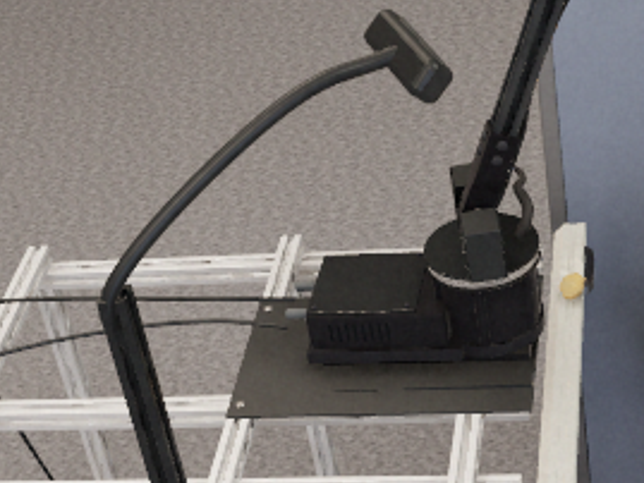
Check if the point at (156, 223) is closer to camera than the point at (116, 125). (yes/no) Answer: Yes
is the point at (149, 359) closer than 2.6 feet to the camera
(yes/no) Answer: No
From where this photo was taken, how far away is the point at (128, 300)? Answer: Looking through the camera, the point at (128, 300) is about 3.7 feet away.
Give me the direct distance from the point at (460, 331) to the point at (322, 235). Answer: The real-world distance between the point at (460, 331) and the point at (322, 235) is approximately 4.3 feet.
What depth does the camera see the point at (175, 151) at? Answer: Measured from the camera, the point at (175, 151) is 9.7 feet away.
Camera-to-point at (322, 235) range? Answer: Along the camera's viewing axis, the point at (322, 235) is 8.8 feet out.
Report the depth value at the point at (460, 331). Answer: Along the camera's viewing axis, the point at (460, 331) is 4.6 feet out.
